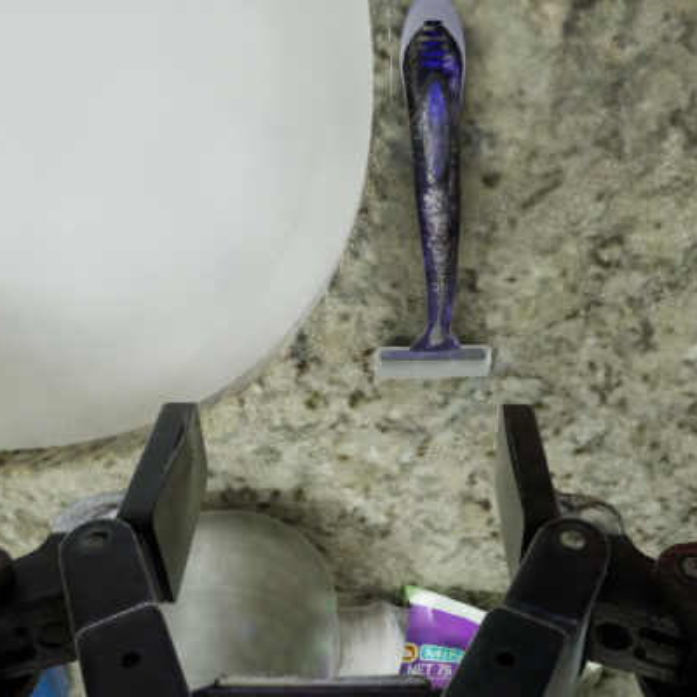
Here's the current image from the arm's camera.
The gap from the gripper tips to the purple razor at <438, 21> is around 4.8 in.
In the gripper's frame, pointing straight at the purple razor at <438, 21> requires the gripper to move up.
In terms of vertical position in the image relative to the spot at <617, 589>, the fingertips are further up.
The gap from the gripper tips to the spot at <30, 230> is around 12.2 in.
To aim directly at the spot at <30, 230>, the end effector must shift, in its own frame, down.
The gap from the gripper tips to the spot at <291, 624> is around 5.5 in.
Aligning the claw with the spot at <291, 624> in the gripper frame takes 1.1 in to the left and 5.0 in down.
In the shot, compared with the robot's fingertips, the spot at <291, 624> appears lower.
